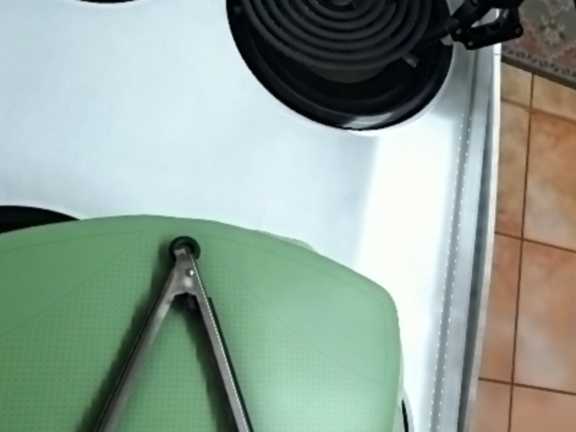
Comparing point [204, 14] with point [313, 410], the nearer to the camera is point [313, 410].
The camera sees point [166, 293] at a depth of 0.415 metres.
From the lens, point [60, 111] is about 0.675 metres away.
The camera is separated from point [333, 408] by 0.433 metres.
